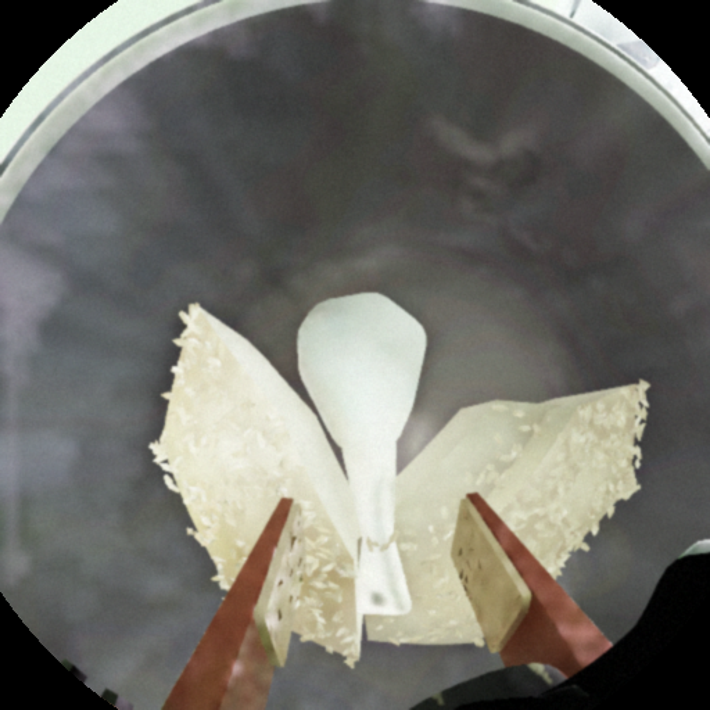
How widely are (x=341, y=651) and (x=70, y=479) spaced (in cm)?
13.7

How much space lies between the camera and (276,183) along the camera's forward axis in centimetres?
9.3

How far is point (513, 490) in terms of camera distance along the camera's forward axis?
98 mm

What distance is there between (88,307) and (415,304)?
0.149 metres

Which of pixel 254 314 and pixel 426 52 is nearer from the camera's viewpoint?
pixel 426 52

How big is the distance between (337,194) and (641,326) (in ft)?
0.507

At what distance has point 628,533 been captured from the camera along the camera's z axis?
3.34 inches

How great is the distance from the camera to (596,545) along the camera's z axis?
0.100 m

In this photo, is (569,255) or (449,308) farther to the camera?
(449,308)

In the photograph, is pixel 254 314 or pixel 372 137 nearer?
pixel 372 137

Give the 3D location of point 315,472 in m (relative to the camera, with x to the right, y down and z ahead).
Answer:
(-0.016, 0.047, 0.110)

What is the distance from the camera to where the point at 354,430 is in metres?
0.130

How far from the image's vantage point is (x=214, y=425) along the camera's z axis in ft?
0.323

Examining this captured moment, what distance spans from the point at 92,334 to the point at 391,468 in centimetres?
12.7

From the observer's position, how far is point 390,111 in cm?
7.2

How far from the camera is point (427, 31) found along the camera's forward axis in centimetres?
4.1

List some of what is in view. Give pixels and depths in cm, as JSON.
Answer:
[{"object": "white rice paddle", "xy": [344, 345], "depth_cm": 14.4}]

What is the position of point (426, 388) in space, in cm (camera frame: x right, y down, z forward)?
(3.8, 1.8, 15.1)
